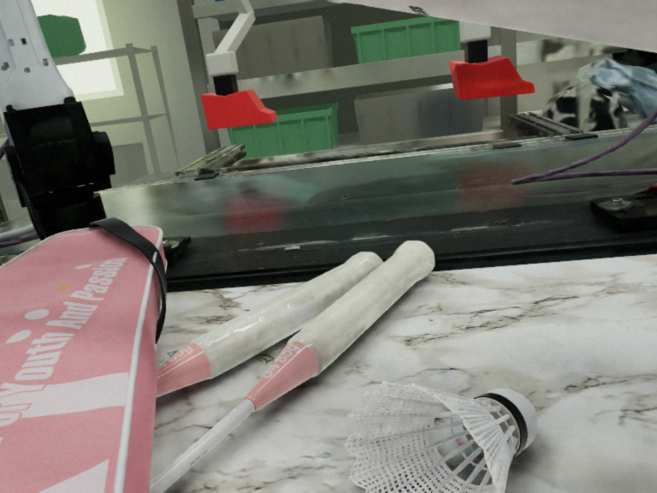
Operator: Say whether pixel x=302, y=254 sits closer to the lens than the badminton racket at x=406, y=262 does.
Robot: no
Operator: Say which is nearer to the lens: pixel x=407, y=460 or pixel x=405, y=215. Tell me briefly.
Robot: The nearer to the camera, of pixel x=407, y=460 and pixel x=405, y=215, is pixel x=407, y=460.
Operator: Is it the case that pixel x=458, y=294 lies farther from the camera than pixel x=24, y=418?
Robot: yes
Operator: Which one's nearer, pixel x=562, y=342 or pixel x=67, y=343? Tell me briefly.
Robot: Pixel x=562, y=342 and pixel x=67, y=343 differ in depth, and the closer of them is pixel x=67, y=343.
